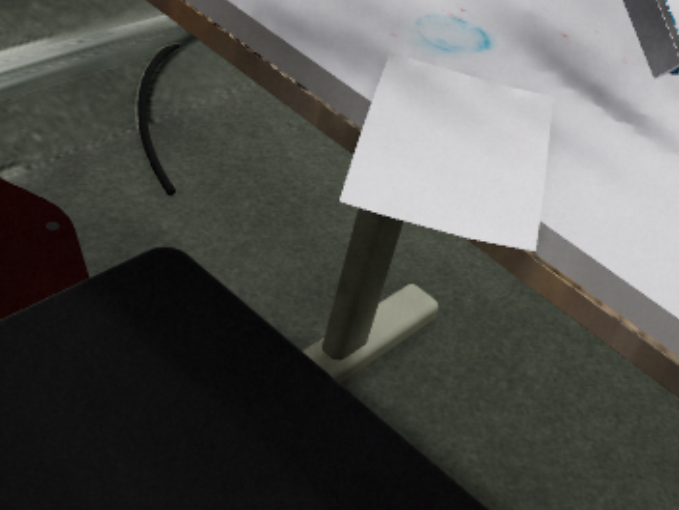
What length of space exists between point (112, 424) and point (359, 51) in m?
0.263

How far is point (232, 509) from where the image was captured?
2.002 feet

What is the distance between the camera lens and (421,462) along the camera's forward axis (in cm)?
66.0

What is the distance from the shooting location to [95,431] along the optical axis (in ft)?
2.076

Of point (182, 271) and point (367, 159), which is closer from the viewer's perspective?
point (367, 159)

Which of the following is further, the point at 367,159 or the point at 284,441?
the point at 284,441

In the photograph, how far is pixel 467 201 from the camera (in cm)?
56.4

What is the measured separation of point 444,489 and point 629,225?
19.7cm

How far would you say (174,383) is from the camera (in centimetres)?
67.0

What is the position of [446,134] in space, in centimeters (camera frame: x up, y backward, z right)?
(6.7, -60.2, 6.0)

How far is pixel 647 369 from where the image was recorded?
54.5cm

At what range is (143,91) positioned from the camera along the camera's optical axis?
5.950 ft

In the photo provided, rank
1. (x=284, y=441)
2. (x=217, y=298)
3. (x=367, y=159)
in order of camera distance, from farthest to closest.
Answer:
(x=217, y=298) → (x=284, y=441) → (x=367, y=159)

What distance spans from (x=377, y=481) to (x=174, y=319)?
6.79 inches

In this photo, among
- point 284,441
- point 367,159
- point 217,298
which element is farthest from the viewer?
point 217,298

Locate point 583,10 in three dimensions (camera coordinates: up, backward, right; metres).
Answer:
(0.174, -0.759, 0.174)

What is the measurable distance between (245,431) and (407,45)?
25.6cm

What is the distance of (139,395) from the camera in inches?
25.93

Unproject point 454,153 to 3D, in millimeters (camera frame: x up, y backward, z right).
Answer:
(56, -589, 63)

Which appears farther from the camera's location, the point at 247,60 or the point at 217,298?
the point at 217,298

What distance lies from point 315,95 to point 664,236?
8.65 inches

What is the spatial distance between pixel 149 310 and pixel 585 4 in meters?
0.373

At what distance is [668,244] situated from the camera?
1.869 ft
